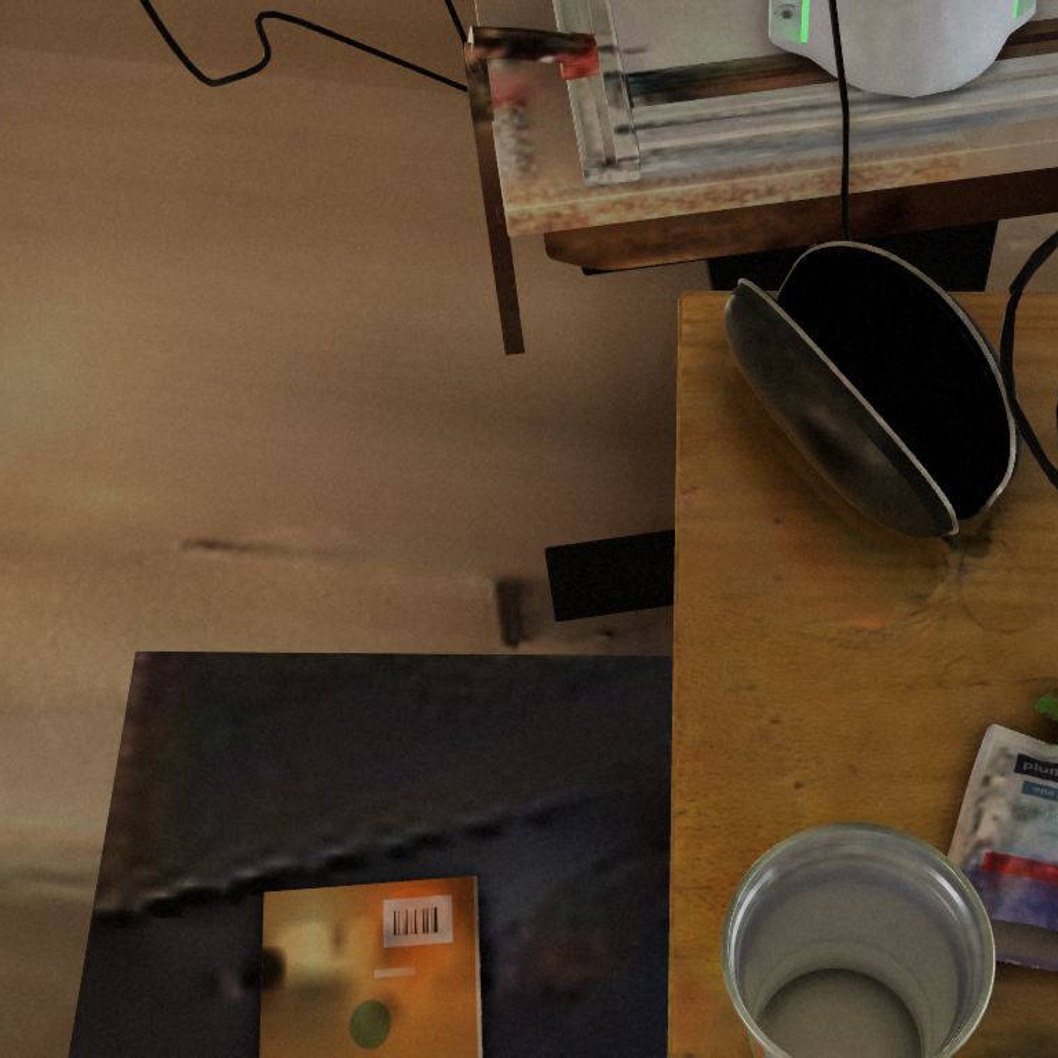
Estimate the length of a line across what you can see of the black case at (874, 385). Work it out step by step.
Physical span ≈ 10.0 cm
Opposite edges: (797, 447), (967, 312)
Span in the image = √((967 − 797)² + (447 − 312)²) = 217 px
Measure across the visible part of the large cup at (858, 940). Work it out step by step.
Physical span ≈ 9.8 cm
Opposite edges: (720, 940), (994, 940)
Span in the image = 994 − 720 = 274 px
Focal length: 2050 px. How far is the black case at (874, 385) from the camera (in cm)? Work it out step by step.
Depth = focal length × physical span / span in the image = 2050 × 10.0 / 217 = 94.5 cm
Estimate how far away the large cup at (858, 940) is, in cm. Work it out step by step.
Depth = focal length × physical span / span in the image = 2050 × 9.8 / 274 = 73.3 cm
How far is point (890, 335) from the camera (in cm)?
101.0
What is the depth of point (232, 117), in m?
2.35
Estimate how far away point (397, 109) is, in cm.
235.1
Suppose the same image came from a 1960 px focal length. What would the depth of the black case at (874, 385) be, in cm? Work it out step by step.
Depth = focal length × physical span / span in the image = 1960 × 10.0 / 217 = 90.3 cm
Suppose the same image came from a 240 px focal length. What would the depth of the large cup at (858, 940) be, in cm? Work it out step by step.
Depth = focal length × physical span / span in the image = 240 × 9.8 / 274 = 8.6 cm
